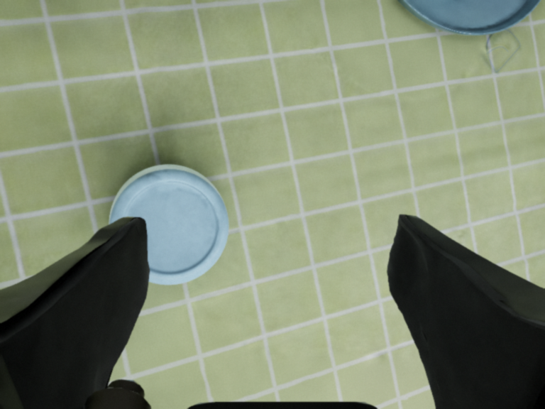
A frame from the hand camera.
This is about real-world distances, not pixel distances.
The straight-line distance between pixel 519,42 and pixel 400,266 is 33 centimeters.
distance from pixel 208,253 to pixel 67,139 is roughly 13 centimeters
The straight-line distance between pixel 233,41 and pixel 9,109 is 15 centimeters.
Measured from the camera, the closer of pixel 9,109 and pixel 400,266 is pixel 400,266.
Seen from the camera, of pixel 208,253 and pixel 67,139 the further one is pixel 67,139.
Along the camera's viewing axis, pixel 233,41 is 29 centimeters out.
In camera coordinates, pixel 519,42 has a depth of 35 centimeters.
